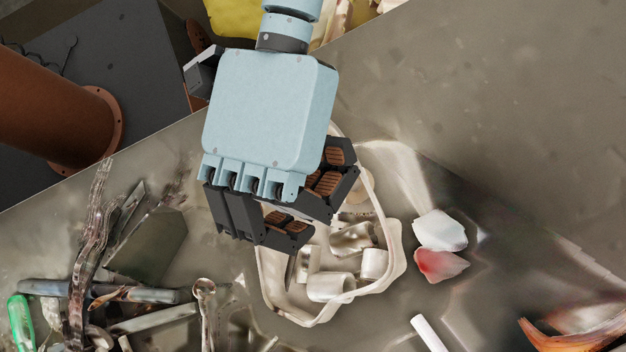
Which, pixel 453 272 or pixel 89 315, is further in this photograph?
pixel 89 315

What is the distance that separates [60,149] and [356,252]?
2.830 ft

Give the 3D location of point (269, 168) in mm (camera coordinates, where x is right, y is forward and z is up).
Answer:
(-33, 588, 5)

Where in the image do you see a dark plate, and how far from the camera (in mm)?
[152, 233], 744 mm

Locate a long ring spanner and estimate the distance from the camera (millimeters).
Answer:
(206, 333), 753 millimeters

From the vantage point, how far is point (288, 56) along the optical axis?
591 mm

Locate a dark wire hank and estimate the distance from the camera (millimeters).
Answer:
[75, 300], 786 millimeters

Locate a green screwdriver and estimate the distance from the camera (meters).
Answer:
(21, 329), 0.817 meters

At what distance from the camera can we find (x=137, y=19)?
155.7 cm

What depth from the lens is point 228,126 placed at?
2.034ft

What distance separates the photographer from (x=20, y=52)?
5.396 ft

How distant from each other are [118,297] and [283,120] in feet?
1.072

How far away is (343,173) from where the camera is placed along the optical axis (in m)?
0.645

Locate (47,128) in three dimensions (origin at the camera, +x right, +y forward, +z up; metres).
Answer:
(-0.464, 1.340, 0.084)

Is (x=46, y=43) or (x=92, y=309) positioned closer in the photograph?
(x=92, y=309)

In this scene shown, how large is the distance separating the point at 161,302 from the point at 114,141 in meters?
0.773

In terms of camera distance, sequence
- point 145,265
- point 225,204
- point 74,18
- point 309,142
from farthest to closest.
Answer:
point 74,18, point 145,265, point 225,204, point 309,142

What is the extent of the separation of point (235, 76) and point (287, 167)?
0.099 m

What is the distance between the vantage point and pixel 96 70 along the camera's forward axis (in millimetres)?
1564

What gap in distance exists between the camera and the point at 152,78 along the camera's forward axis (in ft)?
4.959

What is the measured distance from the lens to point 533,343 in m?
0.649
